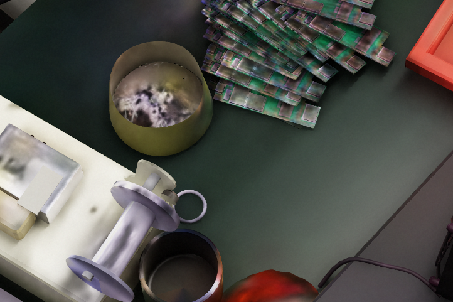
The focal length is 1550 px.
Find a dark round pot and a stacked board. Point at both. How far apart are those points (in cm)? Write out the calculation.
Dark round pot: at (191, 287), depth ~ 118.0 cm
Stacked board: at (230, 24), depth ~ 124.0 cm
Gap across the image ~ 21.0 cm
Depth gap = 124.0 - 118.0 = 6.0 cm
Distance = sqrt(gap across the image**2 + depth gap**2) = sqrt(21.0**2 + 6.0**2) = 21.8 cm
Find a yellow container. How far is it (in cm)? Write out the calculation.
Location: (194, 127)
Opposite edges: (161, 41), (161, 156)
Size in the image = 156 - 41 = 115 px
Actual size ~ 9.0 cm
Depth = focal length * actual size / size in the image = 1550 * 9.0 / 115 = 121.3 cm
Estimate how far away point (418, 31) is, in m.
1.247
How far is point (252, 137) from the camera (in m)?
1.225
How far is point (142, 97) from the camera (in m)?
1.231
